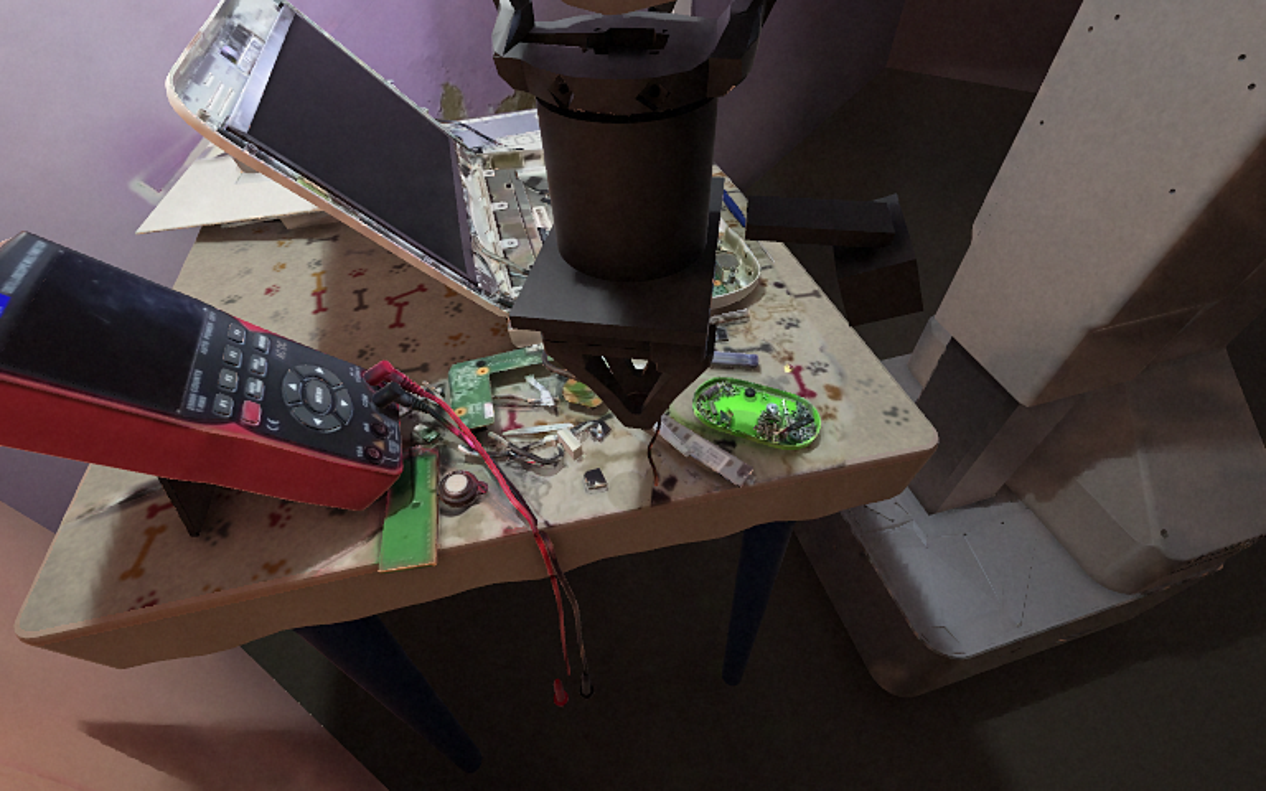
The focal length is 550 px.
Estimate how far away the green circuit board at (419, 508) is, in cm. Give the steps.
Physical size ≈ 2.9 cm
Edges: (386, 507), (438, 509)
Apparent size = √((438 − 386)² + (509 − 507)²) = 52 px
Depth = focal length × physical size ÷ apparent size = 550 × 2.9 ÷ 52 = 30.7 cm
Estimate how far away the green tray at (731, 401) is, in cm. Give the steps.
Physical size ≈ 7.9 cm
Edges: (694, 394), (818, 430)
Apparent size = √((818 − 694)² + (430 − 394)²) = 129 px
Depth = focal length × physical size ÷ apparent size = 550 × 7.9 ÷ 129 = 33.7 cm
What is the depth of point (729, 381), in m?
0.36
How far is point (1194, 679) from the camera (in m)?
0.90
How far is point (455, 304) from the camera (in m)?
0.43
